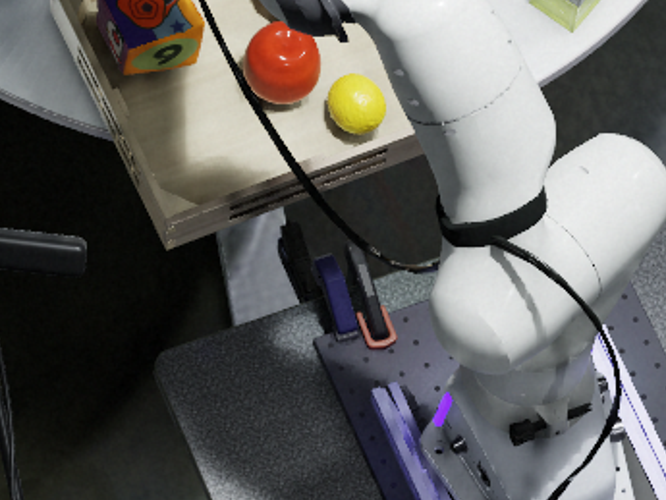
The distance from the camera to the colourful activity cube at 155,27 is 14.5 ft.
The camera depth at the yellow fruit at 350,112 is 14.5 ft.
From the lens, point 26,458 is about 16.7 ft away.
From the viewpoint of this photo, point 404,130 is 14.5 ft away.
The distance between the camera and point 589,358 comes out to 13.6 ft.
The distance from the camera to point 358,68 is 14.8 ft.
